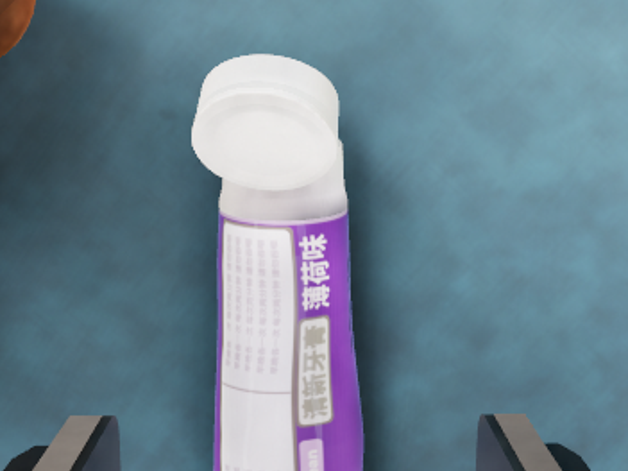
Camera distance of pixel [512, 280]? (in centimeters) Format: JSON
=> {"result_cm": 27.0}
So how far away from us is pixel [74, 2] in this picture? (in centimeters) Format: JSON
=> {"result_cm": 25.5}
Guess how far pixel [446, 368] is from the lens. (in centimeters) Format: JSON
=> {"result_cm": 27.5}
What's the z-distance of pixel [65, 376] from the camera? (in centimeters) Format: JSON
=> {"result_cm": 27.4}
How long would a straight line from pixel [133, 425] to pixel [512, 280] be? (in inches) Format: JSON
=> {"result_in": 4.6}
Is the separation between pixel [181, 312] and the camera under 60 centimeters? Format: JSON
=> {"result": true}
